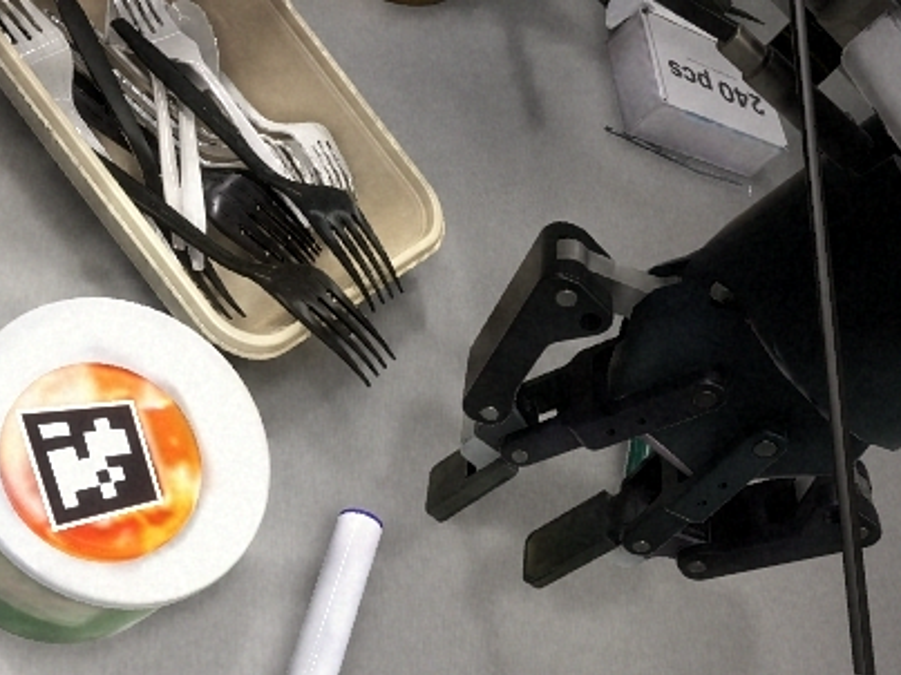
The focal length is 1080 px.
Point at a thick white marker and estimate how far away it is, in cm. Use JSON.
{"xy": [345, 555], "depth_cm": 42.4}
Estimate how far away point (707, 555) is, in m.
0.337
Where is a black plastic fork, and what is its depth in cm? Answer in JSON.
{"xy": [233, 208], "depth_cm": 46.3}
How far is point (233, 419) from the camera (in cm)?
36.2
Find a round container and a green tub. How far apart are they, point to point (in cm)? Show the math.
Round container: at (139, 461), depth ≈ 32.8 cm
Green tub: at (39, 593), depth ≈ 32.6 cm
Difference across the image ≈ 5.0 cm
Depth difference = 32.8 - 32.6 = 0.2 cm
Straight-line distance = √(difference across the image² + depth difference²) = √(5.0² + 0.2²) = 5.0 cm
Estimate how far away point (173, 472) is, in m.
0.333
